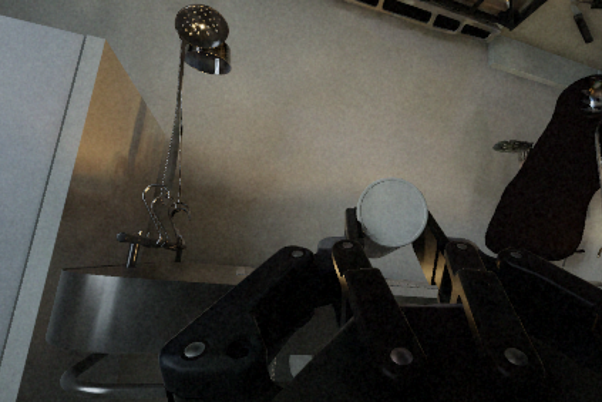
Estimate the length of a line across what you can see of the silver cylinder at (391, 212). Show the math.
Physical size ≈ 3.3 cm
Opposite edges: (384, 178), (400, 247)
Size in pixels = √((400 − 384)² + (247 − 178)²) = 71 px
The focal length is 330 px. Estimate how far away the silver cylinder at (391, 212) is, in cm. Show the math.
Depth = focal length × physical size ÷ size in pixels = 330 × 3.3 ÷ 71 = 15.3 cm
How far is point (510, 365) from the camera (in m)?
0.070
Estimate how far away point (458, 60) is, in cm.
97.2
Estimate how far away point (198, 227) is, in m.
0.687
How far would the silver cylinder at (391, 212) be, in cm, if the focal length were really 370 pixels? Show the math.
Depth = focal length × physical size ÷ size in pixels = 370 × 3.3 ÷ 71 = 17.2 cm
